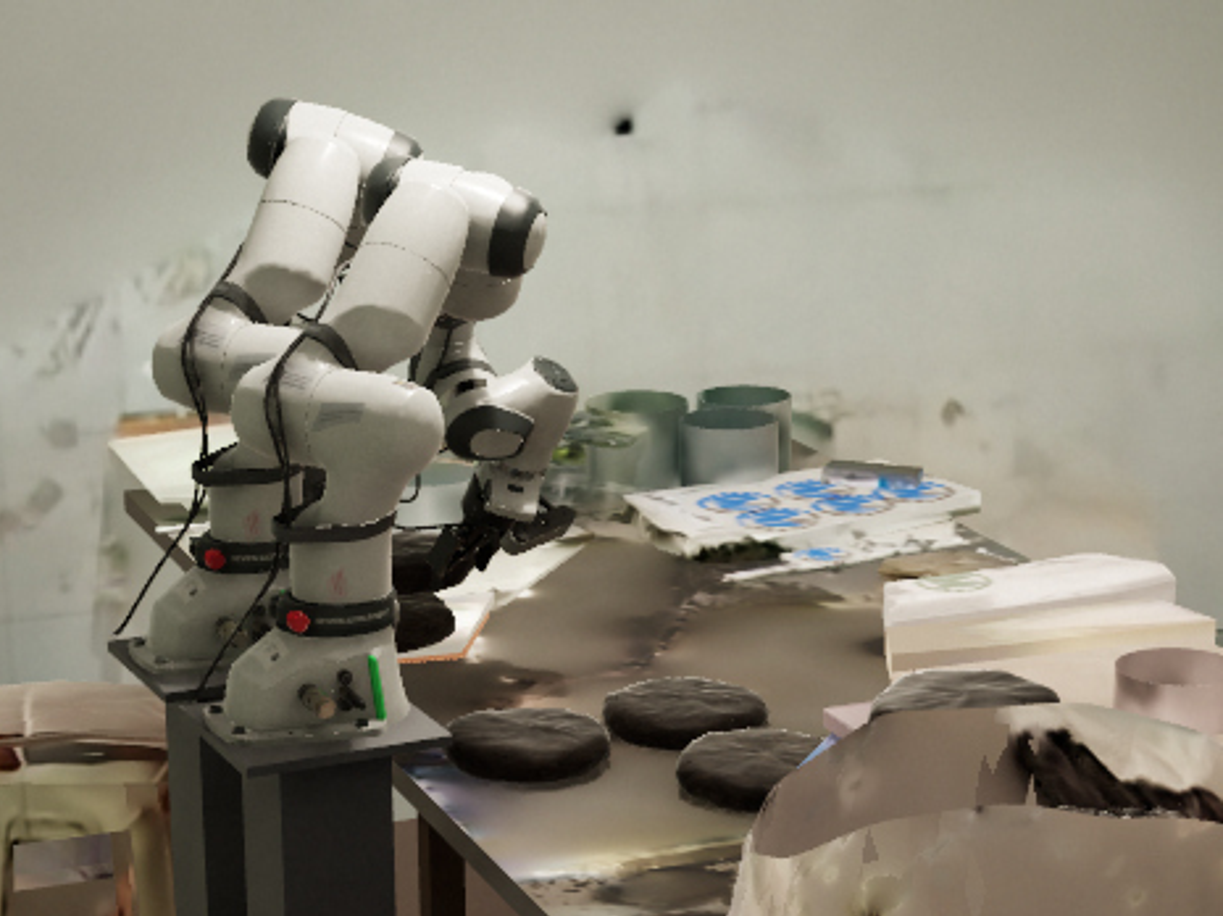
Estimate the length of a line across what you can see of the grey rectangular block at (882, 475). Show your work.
Actual size ≈ 16.4 cm
Edges: (821, 471), (922, 478)
Size in the image = √((922 - 821)² + (478 - 471)²) = 101 px
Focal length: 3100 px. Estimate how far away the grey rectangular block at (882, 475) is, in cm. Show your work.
Distance = focal length × actual size / size in the image = 3100 × 16.4 / 101 = 503.4 cm
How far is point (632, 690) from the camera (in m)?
3.944
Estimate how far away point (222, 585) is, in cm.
360.6
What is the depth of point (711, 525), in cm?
474.2
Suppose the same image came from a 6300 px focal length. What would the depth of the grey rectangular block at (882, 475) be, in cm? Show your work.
Distance = focal length × actual size / size in the image = 6300 × 16.4 / 101 = 1023.0 cm
